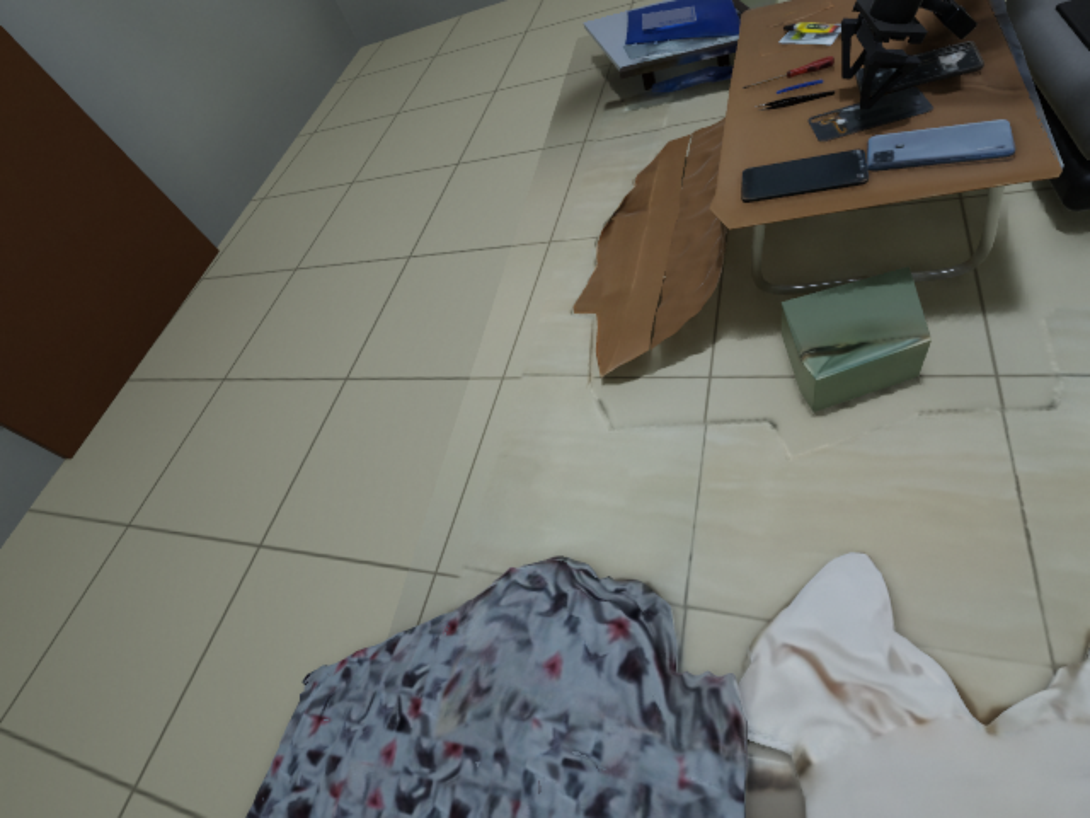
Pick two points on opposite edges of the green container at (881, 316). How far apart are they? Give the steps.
Real size ≈ 17.2 cm
Opposite edges: (840, 286), (875, 391)
Size in the image = √((875 - 840)² + (391 - 286)²) = 111 px
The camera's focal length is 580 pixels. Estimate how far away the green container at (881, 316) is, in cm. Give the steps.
Depth = focal length · real size / size in the image = 580 · 17.2 / 111 = 89.9 cm
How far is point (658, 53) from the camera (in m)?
1.456
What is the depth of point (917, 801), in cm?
58.4
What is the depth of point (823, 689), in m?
0.673
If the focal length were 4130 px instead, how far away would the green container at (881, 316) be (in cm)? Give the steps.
Depth = focal length · real size / size in the image = 4130 · 17.2 / 111 = 640.0 cm
